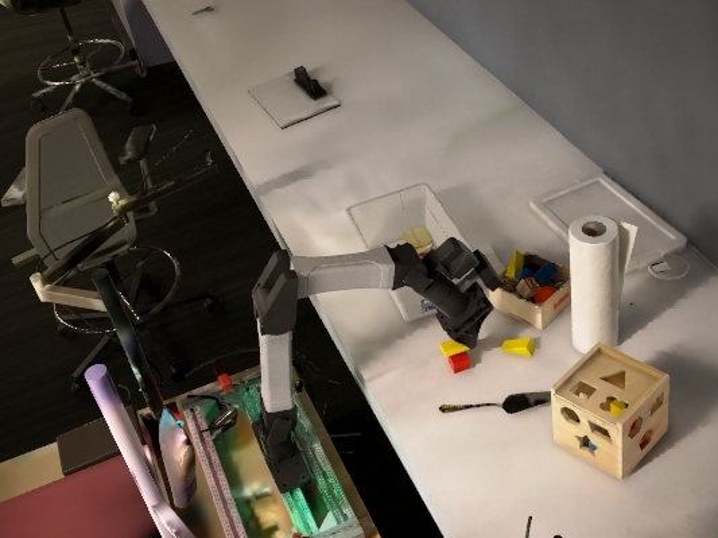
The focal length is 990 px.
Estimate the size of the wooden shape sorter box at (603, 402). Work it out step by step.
Actual span ≈ 21.3 cm
Endpoints: (560, 378), (661, 436)
Span in pixels = sqrt((661 - 560)^2 + (436 - 378)^2) = 116 px
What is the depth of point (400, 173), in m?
2.534
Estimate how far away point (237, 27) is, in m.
3.409
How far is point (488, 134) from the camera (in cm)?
259.0
